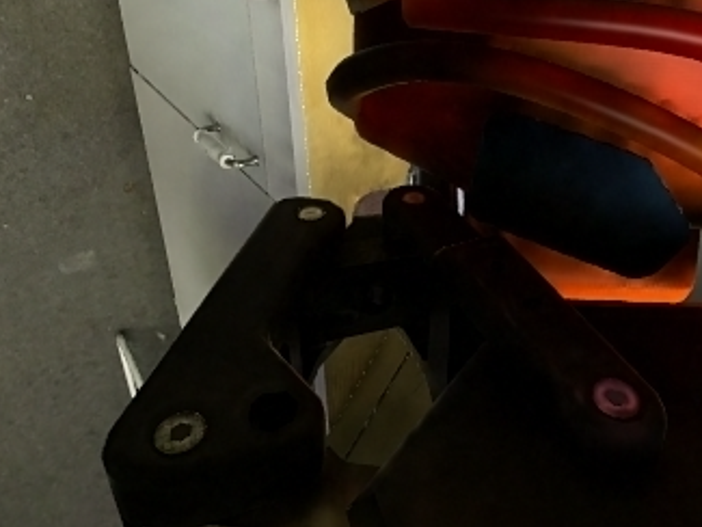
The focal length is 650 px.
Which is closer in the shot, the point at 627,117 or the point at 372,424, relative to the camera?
the point at 627,117

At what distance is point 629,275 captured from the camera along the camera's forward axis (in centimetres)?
10.7

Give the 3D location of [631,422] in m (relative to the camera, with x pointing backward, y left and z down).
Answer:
(-0.070, -0.031, 0.017)

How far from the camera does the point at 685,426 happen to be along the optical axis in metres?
0.076

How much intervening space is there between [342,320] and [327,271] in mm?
11

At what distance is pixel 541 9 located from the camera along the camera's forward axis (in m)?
0.080

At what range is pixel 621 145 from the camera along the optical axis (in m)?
0.097

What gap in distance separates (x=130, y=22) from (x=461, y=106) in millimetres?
1161

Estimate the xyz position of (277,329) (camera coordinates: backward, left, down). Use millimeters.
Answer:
(-97, 10, 9)

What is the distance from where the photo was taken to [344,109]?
0.113 metres

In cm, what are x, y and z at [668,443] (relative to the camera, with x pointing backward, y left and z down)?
(-7.4, -3.8, 2.1)

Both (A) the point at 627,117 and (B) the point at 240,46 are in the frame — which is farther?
(B) the point at 240,46

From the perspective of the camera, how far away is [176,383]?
0.086 meters

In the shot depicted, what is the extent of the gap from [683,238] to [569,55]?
0.118 feet

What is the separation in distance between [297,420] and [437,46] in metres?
0.054

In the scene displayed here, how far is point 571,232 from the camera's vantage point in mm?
104

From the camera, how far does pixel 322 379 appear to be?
0.712m

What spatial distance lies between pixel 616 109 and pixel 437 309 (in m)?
0.042

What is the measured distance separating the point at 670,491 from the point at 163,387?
0.196 feet

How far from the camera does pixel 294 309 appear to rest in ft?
0.340
